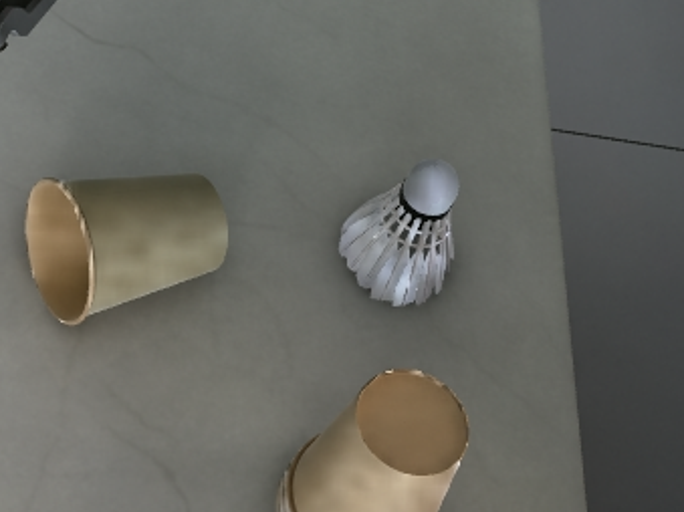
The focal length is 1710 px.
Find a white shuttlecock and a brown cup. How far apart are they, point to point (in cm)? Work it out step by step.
White shuttlecock: pixel (416, 275), depth ≈ 89.1 cm
Brown cup: pixel (402, 418), depth ≈ 74.6 cm
Gap across the image ≈ 5.5 cm
Depth gap = 89.1 - 74.6 = 14.5 cm
Straight-line distance = sqrt(gap across the image^2 + depth gap^2) = sqrt(5.5^2 + 14.5^2) = 15.5 cm
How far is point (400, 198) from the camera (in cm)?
87.1
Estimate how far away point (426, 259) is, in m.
0.884
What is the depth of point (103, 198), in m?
0.825
